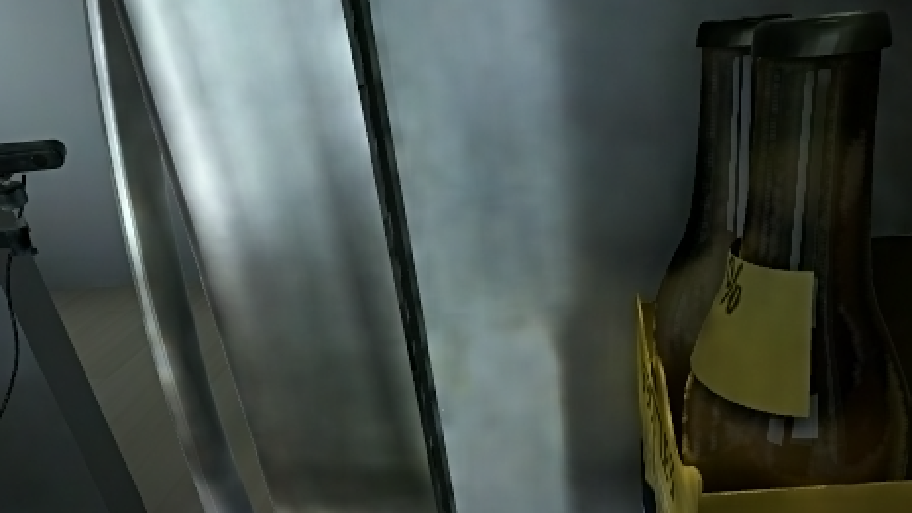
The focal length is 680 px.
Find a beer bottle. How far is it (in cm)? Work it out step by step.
Pixel: (777, 419)
Opposite edges: (776, 19), (800, 487)
Size in the image = sqrt((800 - 776)**2 + (487 - 19)**2) = 469 px
Physical size ~ 10.5 cm
Depth = focal length * physical size / size in the image = 680 * 10.5 / 469 = 15.2 cm
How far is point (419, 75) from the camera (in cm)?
24.5
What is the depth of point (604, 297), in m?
0.272
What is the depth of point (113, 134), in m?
0.317
